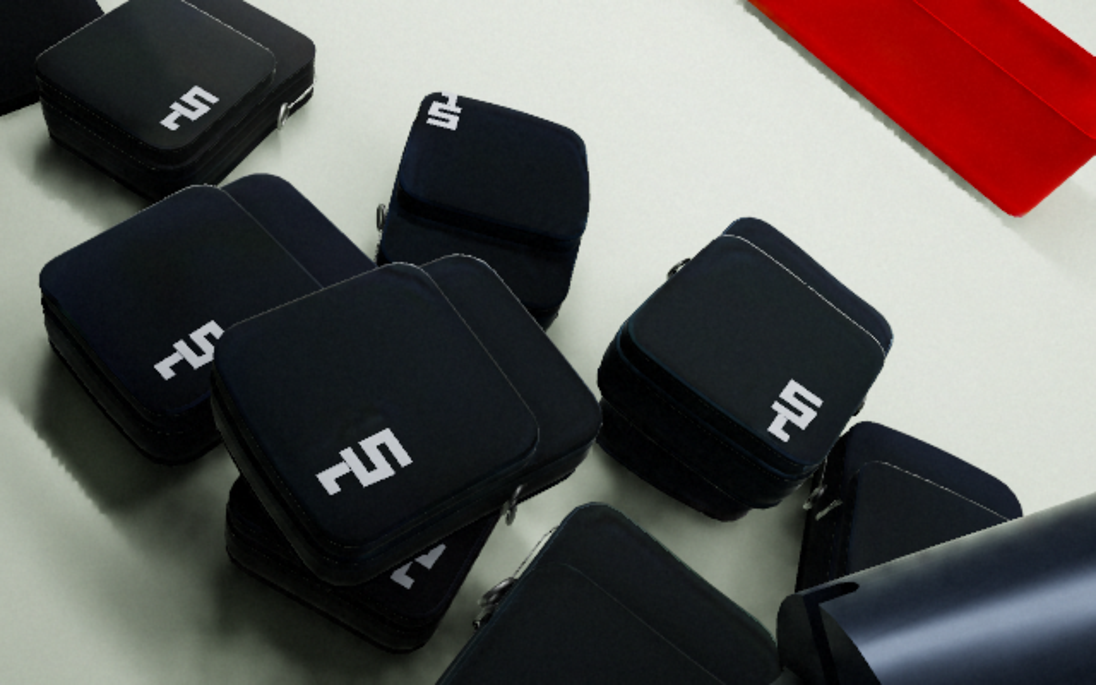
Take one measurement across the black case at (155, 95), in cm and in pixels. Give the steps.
True size ≈ 18.3 cm
Edges: (81, 160), (258, 7)
Size in the image = √((258 - 81)² + (160 - 7)²) = 234 px
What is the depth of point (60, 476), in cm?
52.5
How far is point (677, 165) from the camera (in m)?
0.817
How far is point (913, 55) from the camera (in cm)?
89.1
